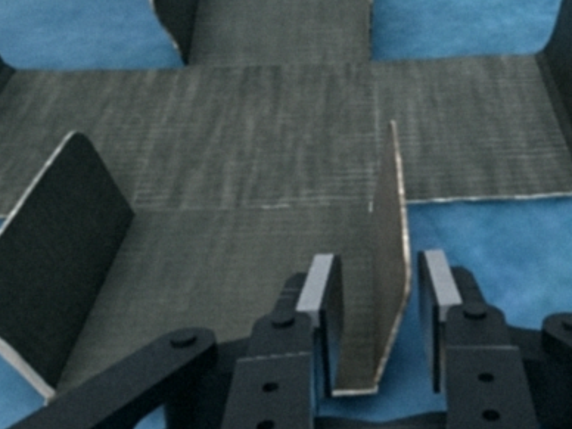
Measured from the camera, the spot at x=170, y=168 is 26.0 centimeters away.
The range from the camera to the unfolded dark cardboard box at x=106, y=246 is 22.3 centimeters.
The range from the camera to the spot at x=257, y=61 is 30.4 centimeters.
From the spot at x=224, y=282 to the unfolded dark cardboard box at x=106, y=246 it is 4.7 centimeters.
The camera's distance to the spot at x=127, y=134 comes out to 27.9 centimeters.
In the depth comparison of the spot at x=158, y=90 and the spot at x=224, y=282, the closer one is the spot at x=224, y=282.
Measured in 3D, the distance from the spot at x=170, y=168 to the spot at x=43, y=142 is 6.5 centimeters.
The range from the camera to the spot at x=338, y=325 is 14.7 centimeters.
